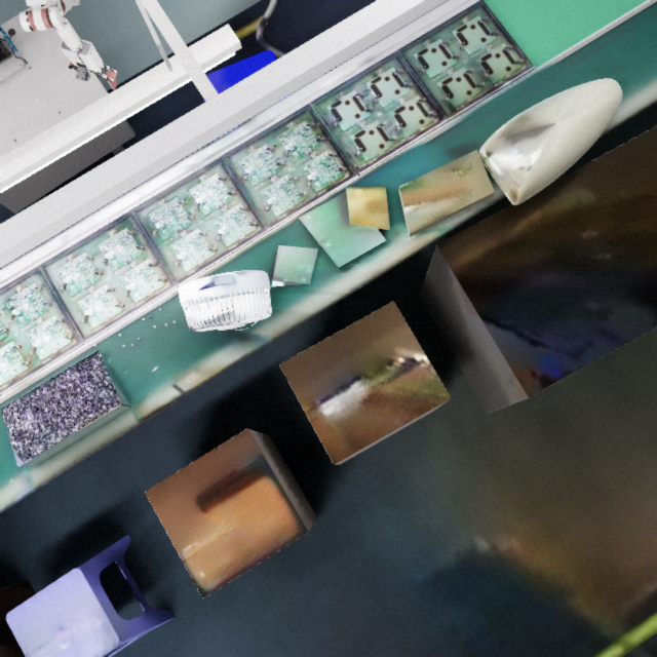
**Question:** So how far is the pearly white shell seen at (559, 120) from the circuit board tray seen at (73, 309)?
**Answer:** About 149 cm.

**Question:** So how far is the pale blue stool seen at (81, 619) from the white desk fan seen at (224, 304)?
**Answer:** About 115 cm.

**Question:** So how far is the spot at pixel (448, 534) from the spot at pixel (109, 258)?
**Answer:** About 155 cm.

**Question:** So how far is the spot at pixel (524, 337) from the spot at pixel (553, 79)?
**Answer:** About 79 cm.

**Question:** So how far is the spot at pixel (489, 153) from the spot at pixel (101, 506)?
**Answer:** About 190 cm.

